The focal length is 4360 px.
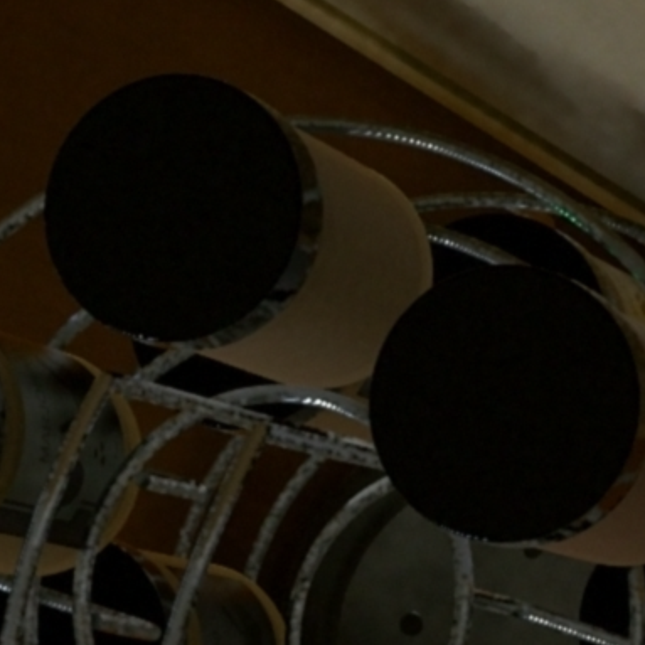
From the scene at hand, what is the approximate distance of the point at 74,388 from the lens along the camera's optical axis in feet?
2.56

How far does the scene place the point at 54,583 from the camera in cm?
85.2

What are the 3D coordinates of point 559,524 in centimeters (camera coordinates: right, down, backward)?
(3.8, 3.2, -69.2)

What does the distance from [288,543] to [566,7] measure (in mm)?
323

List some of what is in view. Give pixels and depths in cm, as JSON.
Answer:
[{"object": "metal spice rack", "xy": [366, 544], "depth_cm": 93.7}]

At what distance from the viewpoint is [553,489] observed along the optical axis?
69.3 centimetres

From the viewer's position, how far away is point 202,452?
958 mm

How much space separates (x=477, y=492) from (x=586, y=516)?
0.059 feet

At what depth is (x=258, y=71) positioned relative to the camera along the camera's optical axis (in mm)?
965

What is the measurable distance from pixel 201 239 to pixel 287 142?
0.070ft

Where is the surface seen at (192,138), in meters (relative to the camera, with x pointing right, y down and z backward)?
(-0.021, -0.030, -0.718)

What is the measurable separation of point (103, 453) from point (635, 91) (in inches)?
5.51

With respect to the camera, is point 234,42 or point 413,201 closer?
point 413,201

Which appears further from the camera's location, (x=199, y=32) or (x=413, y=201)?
(x=199, y=32)

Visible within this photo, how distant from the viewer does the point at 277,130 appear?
714 mm

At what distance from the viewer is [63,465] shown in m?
0.69

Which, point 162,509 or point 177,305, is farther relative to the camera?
point 162,509

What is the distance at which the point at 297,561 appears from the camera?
0.94 meters
